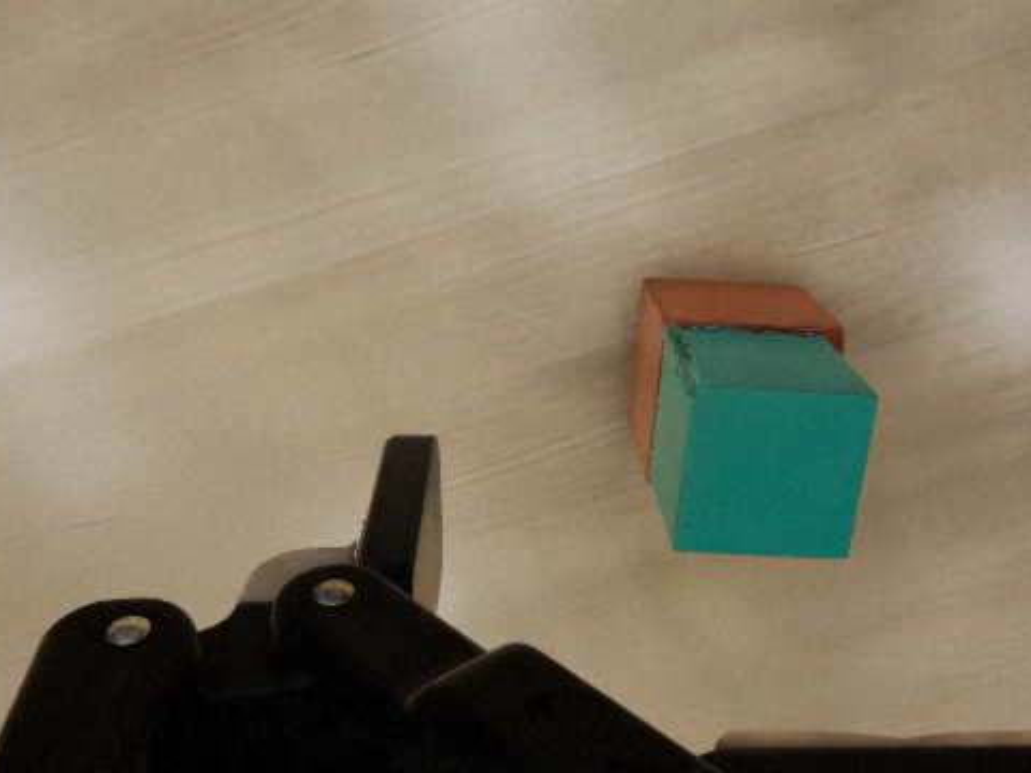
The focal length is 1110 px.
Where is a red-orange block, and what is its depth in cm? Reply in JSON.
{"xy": [694, 297], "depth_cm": 32.8}
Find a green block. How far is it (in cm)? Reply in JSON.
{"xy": [757, 482], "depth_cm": 27.0}
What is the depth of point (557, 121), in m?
0.33
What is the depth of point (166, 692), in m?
0.10
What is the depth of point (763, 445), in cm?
26.7
